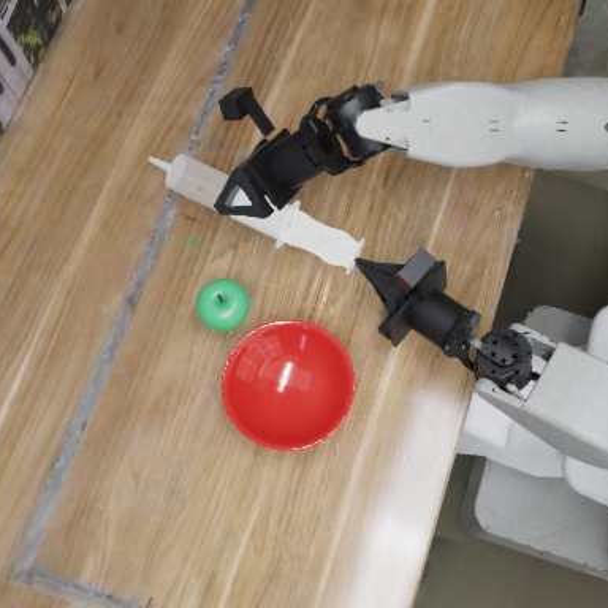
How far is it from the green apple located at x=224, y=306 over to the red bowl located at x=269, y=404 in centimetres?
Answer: 13.8
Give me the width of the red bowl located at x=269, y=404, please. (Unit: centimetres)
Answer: 16.2
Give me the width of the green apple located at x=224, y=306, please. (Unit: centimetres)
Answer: 6.6
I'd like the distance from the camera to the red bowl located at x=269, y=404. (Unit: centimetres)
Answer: 102.8
